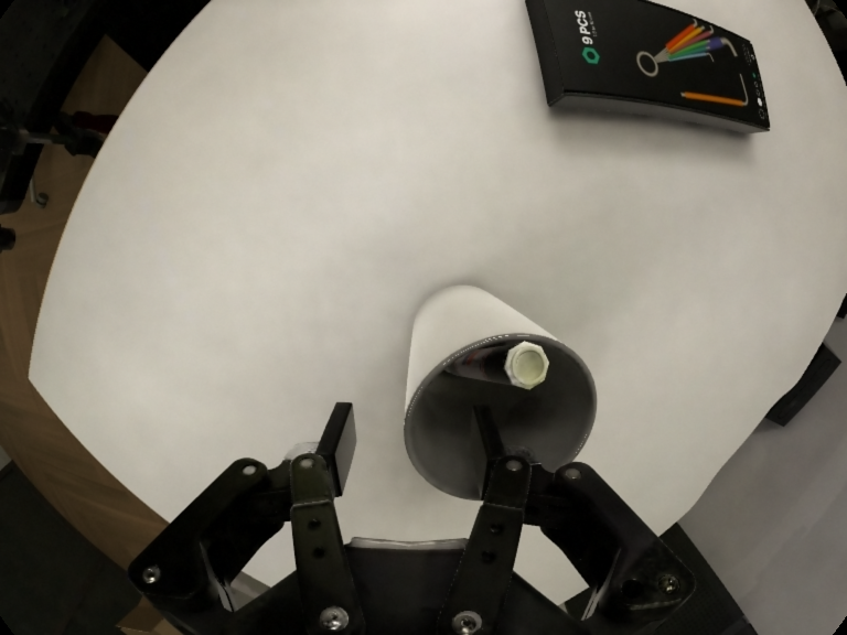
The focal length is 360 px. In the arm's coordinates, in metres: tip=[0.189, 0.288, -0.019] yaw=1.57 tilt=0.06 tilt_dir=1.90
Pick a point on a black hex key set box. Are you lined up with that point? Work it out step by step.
Black hex key set box: at (589, 61)
Spot straight below the gripper: (410, 361)
Offset right in the image: about 0.120 m
Offset up in the image: about 0.201 m
Image right, in the arm's axes = (cos(yaw), sin(yaw)) = (cos(1.57), sin(1.57)) = (0.001, 1.000)
Image up, in the arm's axes = (-sin(yaw), cos(yaw)) = (-1.000, 0.001)
Move = offset right * image right + offset up * image up = 0.120 * (0.001, 1.000) + 0.201 * (-1.000, 0.001) = (-0.201, 0.120) m
Goal = tip + move = (0.189, 0.288) + (-0.201, 0.120) = (-0.012, 0.408) m
Distance to move = sqrt((-0.201)^2 + 0.120^2) = 0.234 m
Lined up (within 0.02 m)? 0.234 >= 0.02, so no
